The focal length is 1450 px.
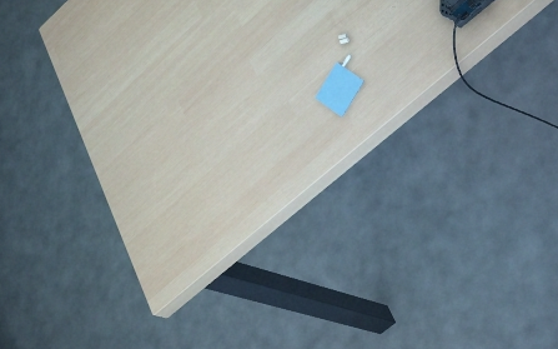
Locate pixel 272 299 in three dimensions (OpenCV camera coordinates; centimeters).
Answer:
(-1.3, 25.8, 299.2)

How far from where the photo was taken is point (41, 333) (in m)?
4.01

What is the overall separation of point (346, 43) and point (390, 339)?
935mm

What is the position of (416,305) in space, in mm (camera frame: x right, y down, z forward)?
(313, 298, 3296)

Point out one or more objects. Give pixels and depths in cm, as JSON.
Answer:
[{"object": "blue square sheet", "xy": [341, 89], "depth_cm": 260.6}]

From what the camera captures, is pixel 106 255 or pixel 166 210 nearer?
pixel 166 210

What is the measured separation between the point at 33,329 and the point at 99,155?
1.22 meters

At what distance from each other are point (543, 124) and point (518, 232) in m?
0.24

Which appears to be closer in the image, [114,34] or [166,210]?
[166,210]

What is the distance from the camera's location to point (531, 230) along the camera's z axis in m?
3.16

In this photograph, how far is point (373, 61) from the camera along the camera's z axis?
2.58m

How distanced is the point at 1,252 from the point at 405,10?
1983 millimetres

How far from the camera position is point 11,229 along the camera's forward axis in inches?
164.52

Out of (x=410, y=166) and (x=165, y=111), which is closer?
(x=165, y=111)

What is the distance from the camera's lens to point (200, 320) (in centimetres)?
367.3

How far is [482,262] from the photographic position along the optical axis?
321.8 centimetres

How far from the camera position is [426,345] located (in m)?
3.26

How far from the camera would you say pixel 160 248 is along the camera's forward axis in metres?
2.79
